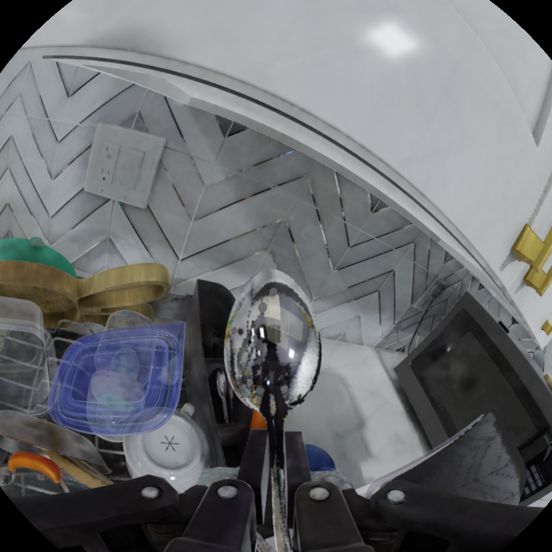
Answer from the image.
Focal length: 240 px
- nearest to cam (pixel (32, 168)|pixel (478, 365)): Pixel (32, 168)
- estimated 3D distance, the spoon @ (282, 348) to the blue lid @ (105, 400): 0.19 m
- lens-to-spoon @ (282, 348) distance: 0.08 m
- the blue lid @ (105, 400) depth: 0.15 m
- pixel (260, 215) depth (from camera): 0.40 m
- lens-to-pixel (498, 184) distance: 0.07 m
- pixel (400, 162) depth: 0.06 m
